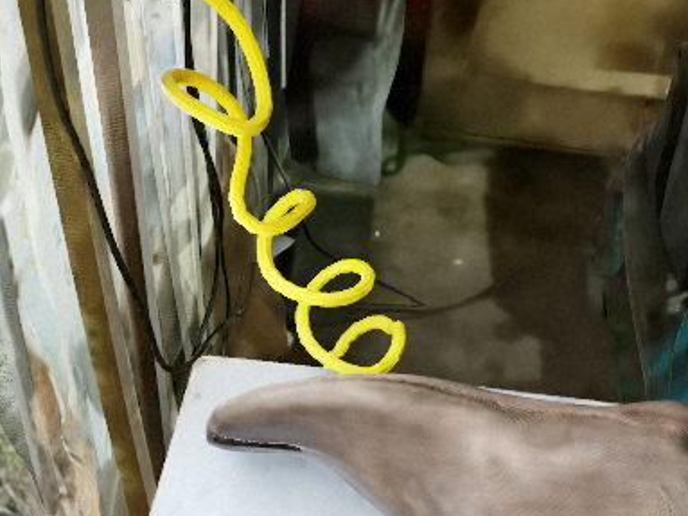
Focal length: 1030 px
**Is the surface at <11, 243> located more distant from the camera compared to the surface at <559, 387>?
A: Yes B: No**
B

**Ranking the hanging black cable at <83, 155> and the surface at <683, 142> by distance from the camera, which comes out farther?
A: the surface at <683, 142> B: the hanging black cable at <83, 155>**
A

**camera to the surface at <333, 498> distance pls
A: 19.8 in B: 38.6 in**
A

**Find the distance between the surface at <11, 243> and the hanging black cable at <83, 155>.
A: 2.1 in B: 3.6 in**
B

